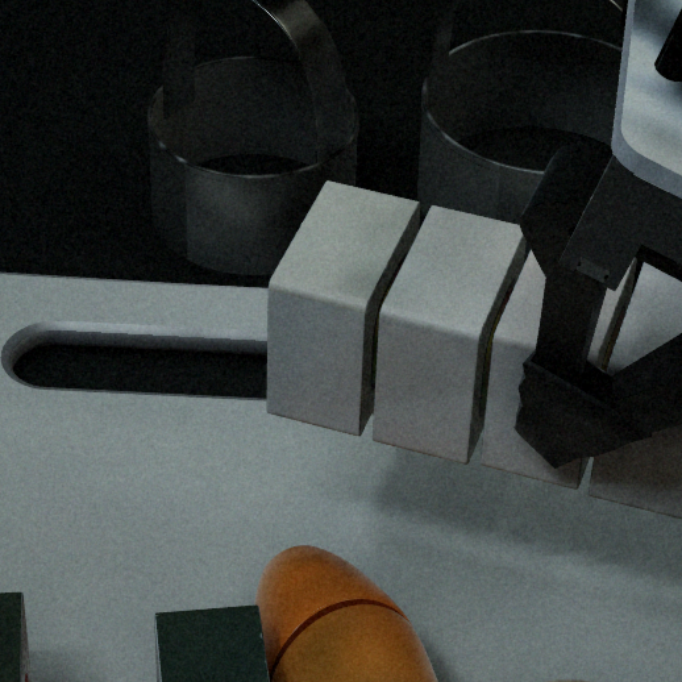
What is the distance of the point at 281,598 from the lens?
45.1 centimetres

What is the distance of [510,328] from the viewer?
429mm

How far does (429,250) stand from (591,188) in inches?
3.16

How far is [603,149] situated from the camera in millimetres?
379

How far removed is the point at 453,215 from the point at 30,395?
0.436ft

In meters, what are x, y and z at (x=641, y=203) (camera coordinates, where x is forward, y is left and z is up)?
(0.325, -0.044, 0.020)

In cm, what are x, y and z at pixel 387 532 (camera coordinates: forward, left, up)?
(50.4, -1.1, -4.4)

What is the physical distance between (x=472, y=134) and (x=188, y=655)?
253 millimetres

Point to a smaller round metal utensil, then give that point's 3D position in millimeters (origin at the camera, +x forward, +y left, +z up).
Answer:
(253, 115), at (619, 24, 63)

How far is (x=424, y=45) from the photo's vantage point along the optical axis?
0.674 metres

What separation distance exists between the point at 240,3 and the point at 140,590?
257 mm

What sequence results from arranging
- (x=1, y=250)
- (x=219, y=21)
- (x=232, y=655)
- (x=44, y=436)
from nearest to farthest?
(x=232, y=655)
(x=44, y=436)
(x=1, y=250)
(x=219, y=21)

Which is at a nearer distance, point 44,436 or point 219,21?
point 44,436

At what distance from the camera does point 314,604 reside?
1.452 ft

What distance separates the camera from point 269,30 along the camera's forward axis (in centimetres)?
67.7

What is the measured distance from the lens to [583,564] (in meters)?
0.498

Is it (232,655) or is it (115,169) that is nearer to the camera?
(232,655)

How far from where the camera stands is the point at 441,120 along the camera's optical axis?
0.624 m
